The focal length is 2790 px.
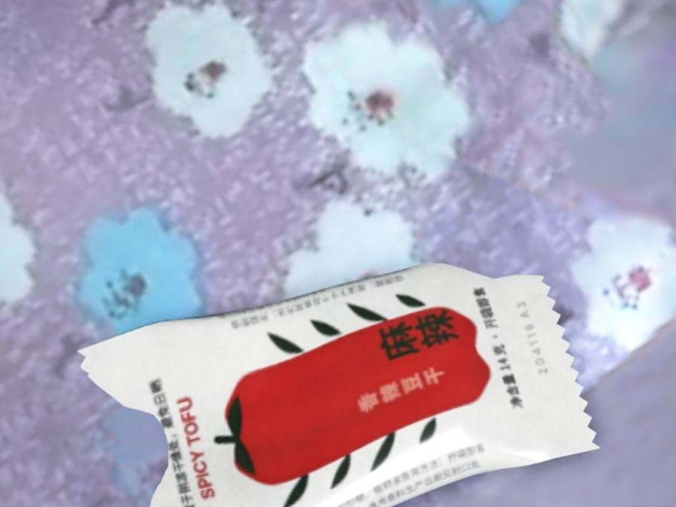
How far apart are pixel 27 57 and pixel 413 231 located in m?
0.07

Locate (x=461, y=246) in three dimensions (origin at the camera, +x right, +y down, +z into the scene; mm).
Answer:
(19, -1, 431)

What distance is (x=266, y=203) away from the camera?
43.4 centimetres

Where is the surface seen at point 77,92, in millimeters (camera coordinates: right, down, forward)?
(-41, -25, 436)

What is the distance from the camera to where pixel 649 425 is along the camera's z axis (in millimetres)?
425

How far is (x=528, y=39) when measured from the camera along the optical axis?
0.44 m

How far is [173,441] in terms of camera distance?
42.6cm

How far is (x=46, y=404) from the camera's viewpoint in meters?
0.43

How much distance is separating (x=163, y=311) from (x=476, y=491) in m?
0.06

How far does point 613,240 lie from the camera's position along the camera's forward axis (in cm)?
42.9

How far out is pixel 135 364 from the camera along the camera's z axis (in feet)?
1.41

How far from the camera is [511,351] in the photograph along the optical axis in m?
0.42

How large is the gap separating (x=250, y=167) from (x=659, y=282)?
2.59 inches

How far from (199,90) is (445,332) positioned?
0.06 meters

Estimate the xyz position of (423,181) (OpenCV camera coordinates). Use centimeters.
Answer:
(1.3, -1.1, 43.4)

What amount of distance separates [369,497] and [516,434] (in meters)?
0.02

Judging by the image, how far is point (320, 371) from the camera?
1.393ft

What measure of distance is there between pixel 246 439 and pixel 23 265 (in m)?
0.04
